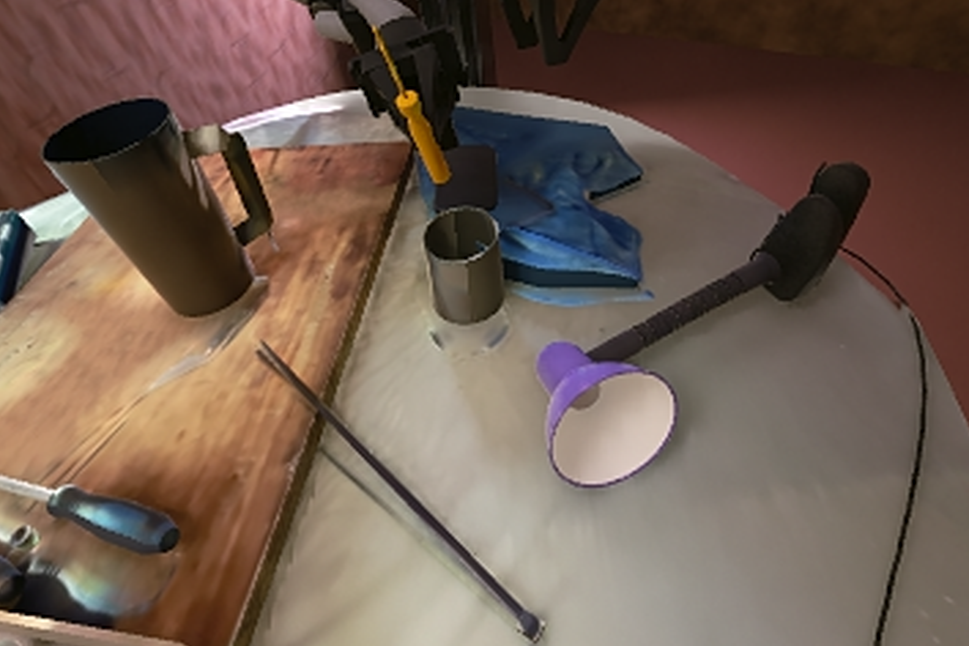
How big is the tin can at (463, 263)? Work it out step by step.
Actual span ≈ 12.0 cm
Opposite edges: (458, 208), (470, 322)
Span in pixels = sqrt((470 - 458)^2 + (322 - 208)^2) = 115 px
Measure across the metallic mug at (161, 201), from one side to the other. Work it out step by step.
Actual span ≈ 15.5 cm
Opposite edges: (114, 243), (240, 134)
Span in pixels = sqrt((240 - 114)^2 + (243 - 134)^2) = 167 px
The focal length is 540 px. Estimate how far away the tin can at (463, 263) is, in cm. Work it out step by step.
Depth = focal length * actual span / span in pixels = 540 * 12.0 / 115 = 56.3 cm
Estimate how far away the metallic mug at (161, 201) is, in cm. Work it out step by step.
Depth = focal length * actual span / span in pixels = 540 * 15.5 / 167 = 50.1 cm
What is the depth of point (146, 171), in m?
0.466
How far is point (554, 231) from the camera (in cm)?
60.6
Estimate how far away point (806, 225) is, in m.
0.455
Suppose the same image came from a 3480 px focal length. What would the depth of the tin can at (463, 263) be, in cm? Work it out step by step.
Depth = focal length * actual span / span in pixels = 3480 * 12.0 / 115 = 363.1 cm
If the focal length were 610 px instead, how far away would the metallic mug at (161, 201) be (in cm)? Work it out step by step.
Depth = focal length * actual span / span in pixels = 610 * 15.5 / 167 = 56.6 cm
